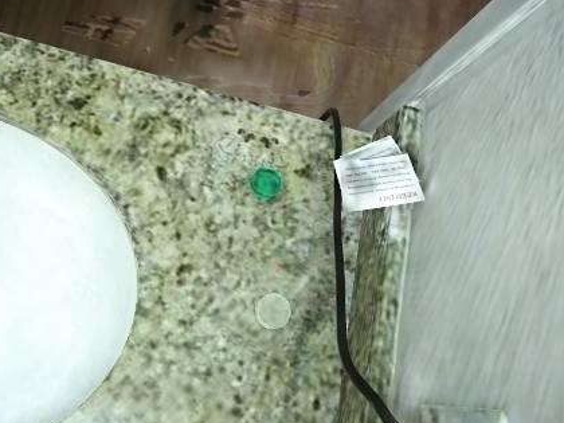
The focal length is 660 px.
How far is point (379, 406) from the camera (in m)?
0.47
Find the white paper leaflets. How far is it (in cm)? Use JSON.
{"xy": [359, 179], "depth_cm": 63.9}
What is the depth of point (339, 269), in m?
0.57
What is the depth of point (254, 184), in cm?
72.3
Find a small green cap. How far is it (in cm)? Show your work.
Pixel: (266, 183)
Edges: (258, 169), (272, 196)
Size in the image = √((272 - 258)² + (196 - 169)²) = 30 px
True size ≈ 3.4 cm
Distance from the camera = focal length · true size / size in the image = 660 · 3.4 / 30 = 74.8 cm
